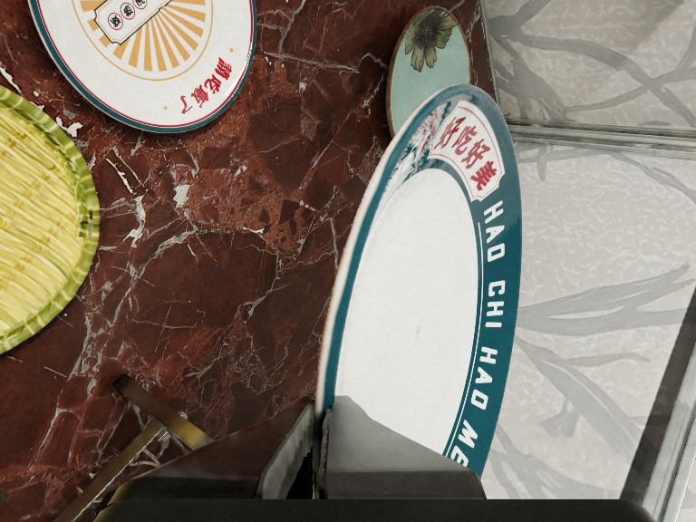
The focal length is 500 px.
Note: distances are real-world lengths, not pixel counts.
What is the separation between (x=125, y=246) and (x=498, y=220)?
0.967 ft

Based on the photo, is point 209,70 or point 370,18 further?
point 370,18

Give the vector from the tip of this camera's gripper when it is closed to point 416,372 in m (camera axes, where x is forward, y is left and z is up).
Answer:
(0.082, -0.038, -0.004)

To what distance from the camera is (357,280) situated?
6.52 inches

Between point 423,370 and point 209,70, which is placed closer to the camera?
point 423,370

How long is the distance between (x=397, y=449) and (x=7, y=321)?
34.9 centimetres

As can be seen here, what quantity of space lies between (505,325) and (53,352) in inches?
12.90

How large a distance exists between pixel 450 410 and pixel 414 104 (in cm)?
48.7

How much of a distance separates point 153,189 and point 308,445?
0.346 m

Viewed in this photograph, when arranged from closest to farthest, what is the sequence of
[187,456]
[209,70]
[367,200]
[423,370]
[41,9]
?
[187,456]
[367,200]
[423,370]
[41,9]
[209,70]

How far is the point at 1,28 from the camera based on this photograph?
0.311 m

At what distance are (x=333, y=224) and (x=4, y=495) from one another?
0.393 meters

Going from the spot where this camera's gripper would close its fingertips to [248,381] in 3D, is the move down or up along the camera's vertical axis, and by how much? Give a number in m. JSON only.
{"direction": "down", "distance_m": 0.086}

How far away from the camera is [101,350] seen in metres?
0.411

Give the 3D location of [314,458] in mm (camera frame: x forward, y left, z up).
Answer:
(125, 8, -49)

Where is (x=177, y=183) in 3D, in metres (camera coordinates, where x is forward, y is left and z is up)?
(0.429, 0.145, 0.066)

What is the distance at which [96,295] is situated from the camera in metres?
0.397

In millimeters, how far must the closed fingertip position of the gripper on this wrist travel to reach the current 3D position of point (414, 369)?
88

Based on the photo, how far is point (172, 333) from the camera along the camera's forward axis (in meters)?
0.461

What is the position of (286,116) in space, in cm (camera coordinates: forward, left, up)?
(50.5, 6.1, 14.5)

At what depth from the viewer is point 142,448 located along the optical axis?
35.9 cm

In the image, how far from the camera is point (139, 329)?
1.421ft

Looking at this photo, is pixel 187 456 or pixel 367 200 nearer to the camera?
pixel 187 456

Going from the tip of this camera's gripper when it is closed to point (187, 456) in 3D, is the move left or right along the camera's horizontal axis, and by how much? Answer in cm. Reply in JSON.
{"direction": "left", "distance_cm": 1.8}

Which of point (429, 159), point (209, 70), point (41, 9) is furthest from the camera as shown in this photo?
point (209, 70)

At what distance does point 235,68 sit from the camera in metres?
0.427

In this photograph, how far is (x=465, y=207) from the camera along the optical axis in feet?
0.802
